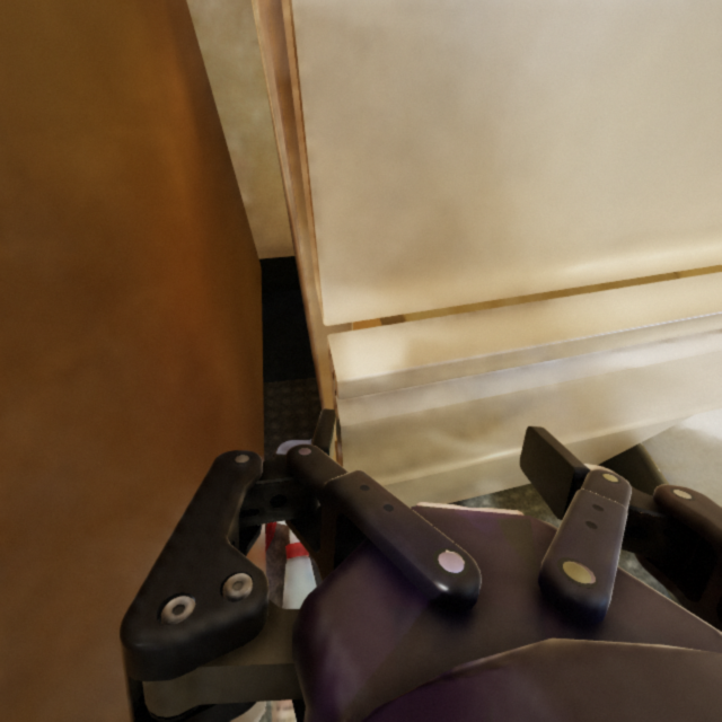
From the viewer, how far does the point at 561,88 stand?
6.7 centimetres

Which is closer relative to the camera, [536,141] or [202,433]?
[536,141]

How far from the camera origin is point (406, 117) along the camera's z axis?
65 mm

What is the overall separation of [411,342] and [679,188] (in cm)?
8.6

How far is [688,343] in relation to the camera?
15.1 cm

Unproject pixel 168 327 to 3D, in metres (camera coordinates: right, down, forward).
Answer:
(-0.132, -0.023, 0.232)

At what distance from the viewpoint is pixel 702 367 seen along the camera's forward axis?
0.554 ft

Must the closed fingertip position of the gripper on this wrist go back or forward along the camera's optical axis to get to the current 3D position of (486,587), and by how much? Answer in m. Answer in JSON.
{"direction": "back", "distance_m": 0.100}

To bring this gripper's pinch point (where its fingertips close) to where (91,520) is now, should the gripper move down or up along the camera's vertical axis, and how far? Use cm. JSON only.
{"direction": "down", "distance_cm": 3.4}

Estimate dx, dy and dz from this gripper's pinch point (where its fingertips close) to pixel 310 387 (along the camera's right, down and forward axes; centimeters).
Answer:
(-13.3, 2.2, 51.7)

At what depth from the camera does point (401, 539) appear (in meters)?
0.071

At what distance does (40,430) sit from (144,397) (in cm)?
7.2

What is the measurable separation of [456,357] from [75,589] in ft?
0.533

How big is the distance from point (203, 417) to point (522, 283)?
25.4 cm

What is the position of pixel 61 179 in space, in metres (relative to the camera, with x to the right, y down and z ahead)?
(-0.130, -0.078, 0.147)

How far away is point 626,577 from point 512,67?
0.107 metres

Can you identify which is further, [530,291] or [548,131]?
[530,291]

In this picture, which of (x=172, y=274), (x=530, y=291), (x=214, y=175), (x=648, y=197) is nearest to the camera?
(x=648, y=197)

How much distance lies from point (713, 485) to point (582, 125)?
583mm

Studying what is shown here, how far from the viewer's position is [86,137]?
16.9cm

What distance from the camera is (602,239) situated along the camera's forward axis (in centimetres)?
10.5

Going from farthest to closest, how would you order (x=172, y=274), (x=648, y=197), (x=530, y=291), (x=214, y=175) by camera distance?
(x=214, y=175) → (x=172, y=274) → (x=530, y=291) → (x=648, y=197)

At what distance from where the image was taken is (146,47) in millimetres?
260

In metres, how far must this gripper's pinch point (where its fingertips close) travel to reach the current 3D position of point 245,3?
0.589

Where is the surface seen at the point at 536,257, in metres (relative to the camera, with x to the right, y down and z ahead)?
(0.055, -0.032, 0.105)

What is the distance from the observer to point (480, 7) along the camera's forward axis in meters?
0.055
